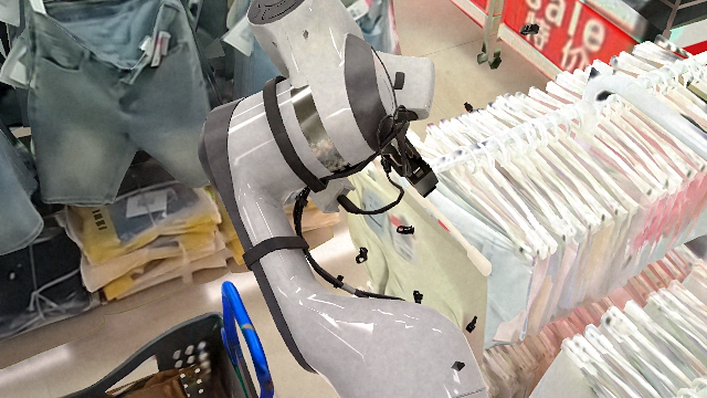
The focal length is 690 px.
<question>Tell me the distance from the camera to the white clothes rack at pixel (598, 79). Report lengths in millimeters. Return JSON.</question>
<answer>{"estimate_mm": 947}</answer>
<question>Estimate how far from the lens the grey denim shorts at pixel (107, 115) is. Report lengths in millimeters. Return JSON.</question>
<answer>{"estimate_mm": 1724}</answer>
<question>closest to cam between the dark grey shopping basket at pixel (201, 346) and the spot at (387, 274)? Return JSON.</question>
<answer>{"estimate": "spot at (387, 274)"}</answer>
<question>What distance separates the white clothes rack at pixel (598, 79) from the spot at (387, 274), in millimeters? Return JSON.</question>
<answer>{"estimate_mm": 416}</answer>
<question>What depth would a depth sensor at the camera report for the spot at (644, 129), in millimeters? Return JSON.</question>
<answer>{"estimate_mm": 1021}</answer>
<question>Which lies at the greater depth: the spot at (51, 12) or the spot at (685, 84)? Return JSON.</question>
<answer>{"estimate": "spot at (51, 12)"}</answer>
<question>Using depth, how far is the grey denim shorts at pixel (107, 115) from the dark grey shopping basket at pixel (201, 346), in millimeters? Return JSON.</question>
<answer>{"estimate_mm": 625}</answer>
